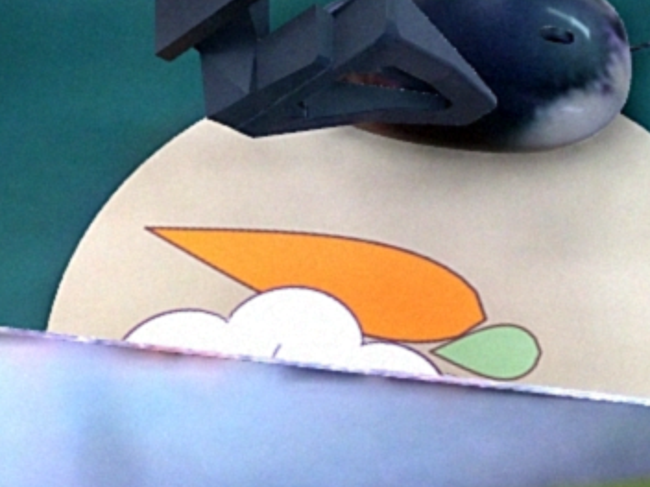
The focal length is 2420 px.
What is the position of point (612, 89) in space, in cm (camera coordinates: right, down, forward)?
(9.5, -5.1, 79.6)

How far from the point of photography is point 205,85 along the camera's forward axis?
0.710 metres

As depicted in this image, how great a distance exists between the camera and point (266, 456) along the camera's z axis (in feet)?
2.028

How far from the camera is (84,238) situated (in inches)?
31.34

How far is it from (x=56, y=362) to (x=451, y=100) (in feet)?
0.597

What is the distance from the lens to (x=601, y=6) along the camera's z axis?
81.3cm

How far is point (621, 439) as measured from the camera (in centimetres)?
61.4

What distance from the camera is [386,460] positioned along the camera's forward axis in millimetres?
621

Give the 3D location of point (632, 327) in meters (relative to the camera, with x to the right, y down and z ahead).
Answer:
(0.098, 0.027, 0.765)

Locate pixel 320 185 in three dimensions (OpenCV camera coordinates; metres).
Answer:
(-0.002, -0.019, 0.801)

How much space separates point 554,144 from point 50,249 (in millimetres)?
169

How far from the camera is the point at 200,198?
801 mm

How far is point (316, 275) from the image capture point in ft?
2.569

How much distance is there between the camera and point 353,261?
0.785 metres

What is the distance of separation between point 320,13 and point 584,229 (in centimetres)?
14.1

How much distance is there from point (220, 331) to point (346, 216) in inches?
2.27

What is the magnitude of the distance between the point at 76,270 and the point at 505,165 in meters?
0.145
